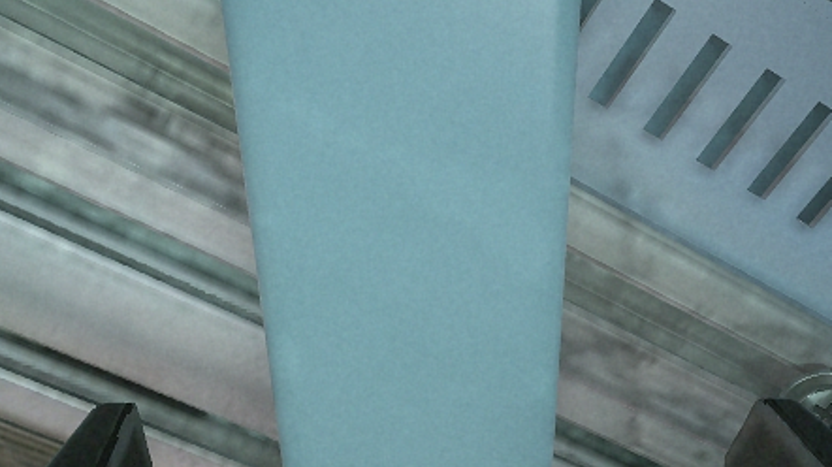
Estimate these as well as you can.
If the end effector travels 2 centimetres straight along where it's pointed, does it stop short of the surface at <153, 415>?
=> yes
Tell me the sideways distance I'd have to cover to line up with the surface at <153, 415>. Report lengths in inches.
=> left 2.0
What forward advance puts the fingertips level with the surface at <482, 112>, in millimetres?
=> 5
